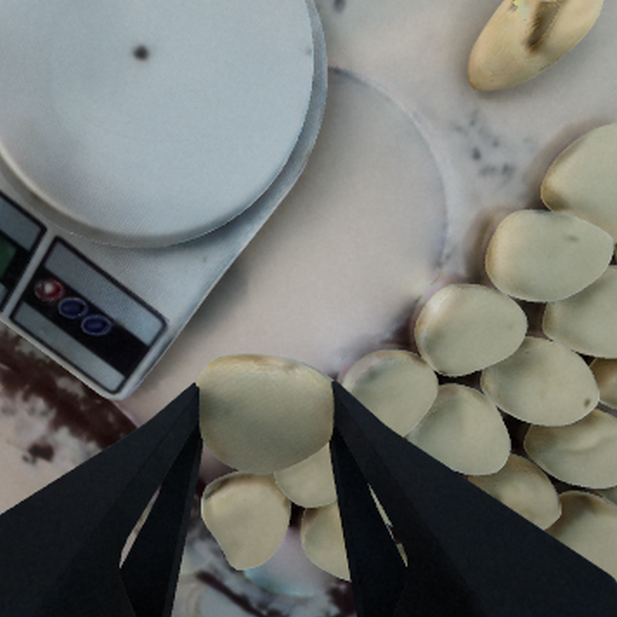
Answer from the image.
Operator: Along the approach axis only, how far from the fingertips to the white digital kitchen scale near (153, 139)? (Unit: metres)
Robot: about 0.064 metres
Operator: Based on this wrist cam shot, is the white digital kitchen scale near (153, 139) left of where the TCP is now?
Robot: yes
